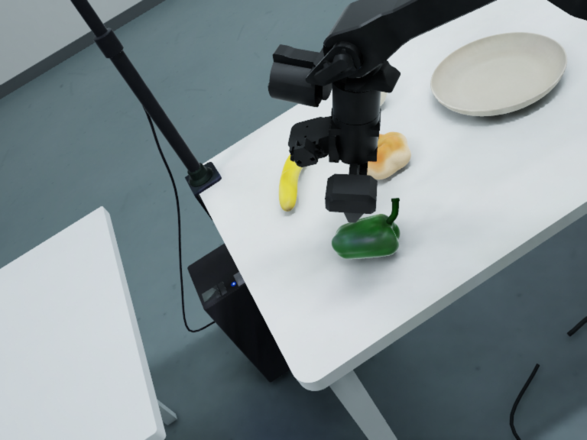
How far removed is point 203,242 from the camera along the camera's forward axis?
7.049ft

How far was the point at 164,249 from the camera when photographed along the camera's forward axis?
2.21m

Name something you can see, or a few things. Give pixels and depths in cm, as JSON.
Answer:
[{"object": "yellow banana", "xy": [289, 190], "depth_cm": 92.1}, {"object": "beige round plate", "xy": [489, 88], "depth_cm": 93.5}, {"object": "black pole mount", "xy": [203, 174], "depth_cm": 106.8}]

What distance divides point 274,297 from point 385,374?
78.8cm

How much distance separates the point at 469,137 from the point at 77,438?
2.513 feet

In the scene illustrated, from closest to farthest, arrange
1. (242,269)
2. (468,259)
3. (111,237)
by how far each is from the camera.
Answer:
(468,259)
(242,269)
(111,237)

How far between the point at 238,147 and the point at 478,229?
55.5 centimetres

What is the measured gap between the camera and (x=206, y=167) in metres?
1.09

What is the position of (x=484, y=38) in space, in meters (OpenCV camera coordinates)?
(0.359, -0.342, 0.996)

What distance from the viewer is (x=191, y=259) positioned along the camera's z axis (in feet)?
6.92

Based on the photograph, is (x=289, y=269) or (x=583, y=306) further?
(x=583, y=306)

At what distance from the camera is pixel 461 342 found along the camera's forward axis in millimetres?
1452

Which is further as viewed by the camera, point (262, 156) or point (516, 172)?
point (262, 156)

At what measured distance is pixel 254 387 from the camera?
1.60 metres

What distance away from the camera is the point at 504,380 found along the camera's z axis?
4.402 feet

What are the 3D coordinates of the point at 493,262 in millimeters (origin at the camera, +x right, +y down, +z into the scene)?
(266, 57, 705)

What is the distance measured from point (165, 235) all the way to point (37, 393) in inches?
56.51

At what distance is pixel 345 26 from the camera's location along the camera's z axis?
53.2 centimetres
